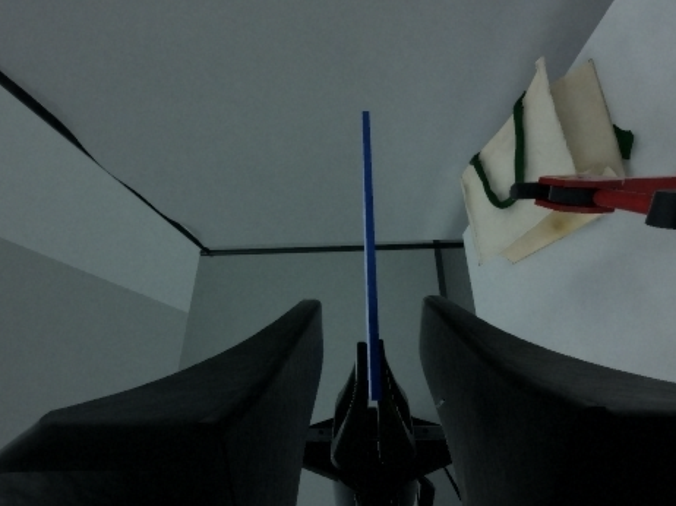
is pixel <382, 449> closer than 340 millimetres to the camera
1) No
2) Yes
2) Yes
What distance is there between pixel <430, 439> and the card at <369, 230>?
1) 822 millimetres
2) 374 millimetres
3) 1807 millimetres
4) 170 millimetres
4) 170 millimetres
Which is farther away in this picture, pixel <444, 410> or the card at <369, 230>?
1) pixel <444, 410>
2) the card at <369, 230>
2) the card at <369, 230>
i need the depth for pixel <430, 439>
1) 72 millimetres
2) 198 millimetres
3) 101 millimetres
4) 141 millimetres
2) 198 millimetres
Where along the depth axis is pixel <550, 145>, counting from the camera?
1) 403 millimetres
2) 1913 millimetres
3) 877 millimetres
1) 403 millimetres
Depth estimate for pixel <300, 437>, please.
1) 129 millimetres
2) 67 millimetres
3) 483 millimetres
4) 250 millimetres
2) 67 millimetres
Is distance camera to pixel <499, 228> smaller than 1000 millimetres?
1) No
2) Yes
2) Yes
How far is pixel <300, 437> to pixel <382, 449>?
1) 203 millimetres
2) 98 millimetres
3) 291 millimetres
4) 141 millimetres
4) 141 millimetres
